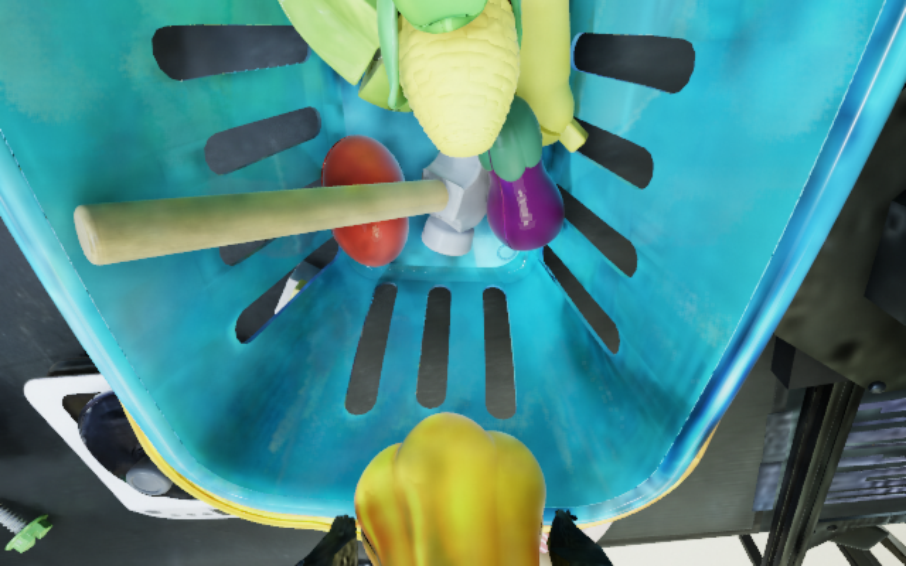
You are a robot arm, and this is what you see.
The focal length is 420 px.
Operator: What's the move from fingertips to the purple vegetable at (532, 193), per gripper axis in m? Round it.
Robot: Estimate: 0.03m right, 0.05m up and 0.11m forward.
Operator: By how much should the gripper move forward to bring its tips level with the wooden handle at (452, 193) in m? Round it.
Robot: The wooden handle at (452, 193) is 0.12m ahead.
Operator: How far vertically does the wooden handle at (452, 193) sit from the gripper's forward line, in the gripper's own frame in m? Round it.
Robot: Target offset 0.05m up.
